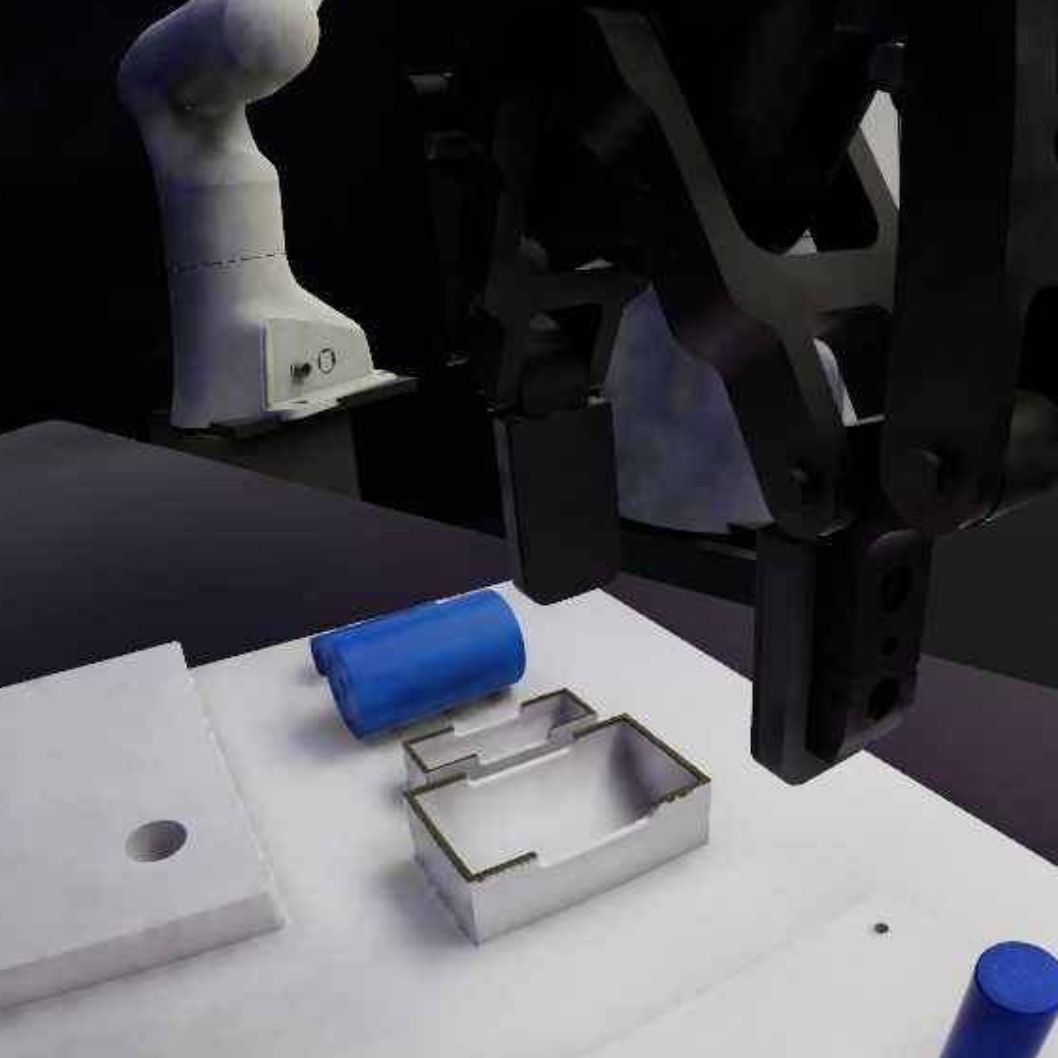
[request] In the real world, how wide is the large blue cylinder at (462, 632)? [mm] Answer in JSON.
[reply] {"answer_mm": 32}
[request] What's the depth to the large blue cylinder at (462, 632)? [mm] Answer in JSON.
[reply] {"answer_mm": 274}
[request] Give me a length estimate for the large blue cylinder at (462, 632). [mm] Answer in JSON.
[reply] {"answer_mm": 64}
